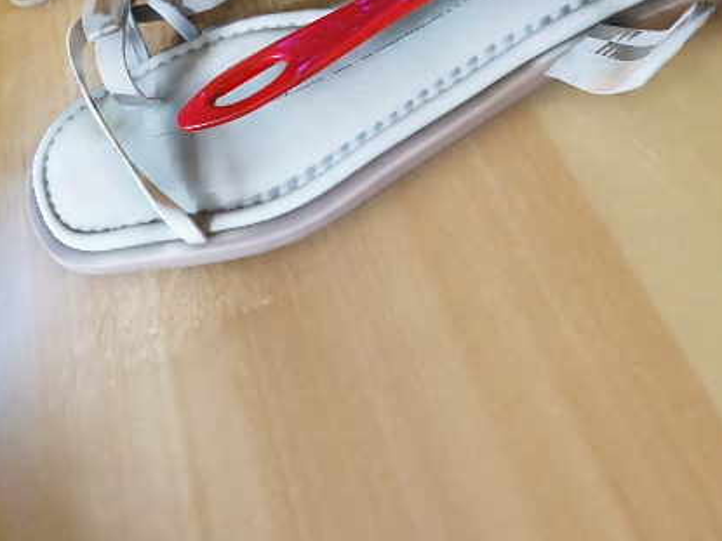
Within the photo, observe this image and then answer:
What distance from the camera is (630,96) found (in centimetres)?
19.2

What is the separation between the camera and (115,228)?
200 mm

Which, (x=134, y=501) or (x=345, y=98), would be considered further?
(x=345, y=98)

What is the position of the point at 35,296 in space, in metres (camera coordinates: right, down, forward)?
(-0.112, 0.009, 0.210)

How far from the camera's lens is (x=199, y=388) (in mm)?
184

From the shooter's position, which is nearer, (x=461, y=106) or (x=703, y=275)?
(x=703, y=275)

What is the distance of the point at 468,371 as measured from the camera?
17.1 cm

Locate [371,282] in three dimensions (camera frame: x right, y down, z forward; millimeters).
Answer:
(2, 3, 186)

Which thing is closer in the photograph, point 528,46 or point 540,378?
point 540,378

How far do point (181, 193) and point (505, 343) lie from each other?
103mm

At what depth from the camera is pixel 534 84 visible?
19.5 cm

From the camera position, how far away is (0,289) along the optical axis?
215 mm

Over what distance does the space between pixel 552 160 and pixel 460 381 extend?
2.61 inches

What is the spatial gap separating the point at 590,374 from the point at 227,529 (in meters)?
0.097

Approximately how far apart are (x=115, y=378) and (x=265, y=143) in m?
0.086

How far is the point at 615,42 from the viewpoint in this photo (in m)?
0.179

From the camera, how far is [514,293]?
177 millimetres

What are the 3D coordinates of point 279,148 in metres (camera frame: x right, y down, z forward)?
(-0.025, -0.037, 0.197)

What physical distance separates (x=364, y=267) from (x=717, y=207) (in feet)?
0.283

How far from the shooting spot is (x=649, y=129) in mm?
187

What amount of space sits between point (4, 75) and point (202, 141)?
0.412ft
